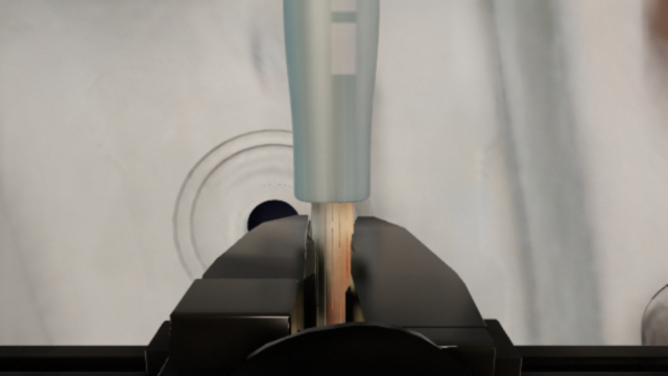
**Question:** How far away from the viewer does pixel 379,65 sit?
**Answer:** approx. 0.160 metres

**Question:** What's the depth of pixel 462,133 in this frame?
**Answer:** approx. 0.164 metres

**Question:** pixel 540,332 vs pixel 666,184, which is further away
**Answer:** pixel 540,332

**Question:** What distance is pixel 20,249 from the camera at?
**Answer:** approx. 0.169 metres

**Question:** Depth of pixel 492,170 from the viewer?
**Answer:** approx. 0.166 metres

**Question:** Depth reading at pixel 85,298?
**Answer:** approx. 0.181 metres

**Question:** Length of the straight line joining pixel 462,133 and pixel 492,170?
**Answer:** approx. 0.016 metres

